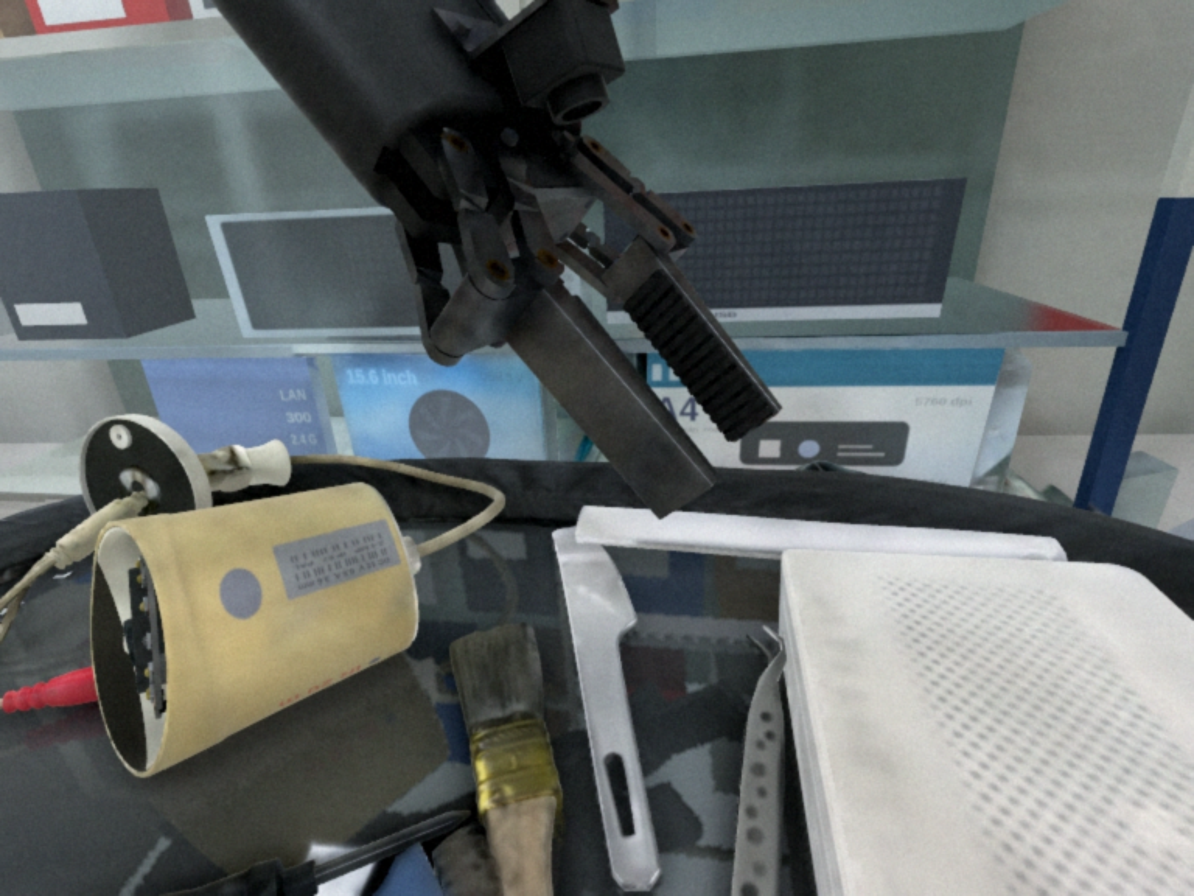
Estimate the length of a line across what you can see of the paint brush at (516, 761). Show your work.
Physical size ~ 2.1 cm
Edges: (472, 769), (553, 755)
Size in the image = sqrt((553 - 472)**2 + (769 - 755)**2) = 82 px
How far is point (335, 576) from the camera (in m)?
0.168
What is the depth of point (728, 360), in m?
0.198
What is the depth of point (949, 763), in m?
0.123
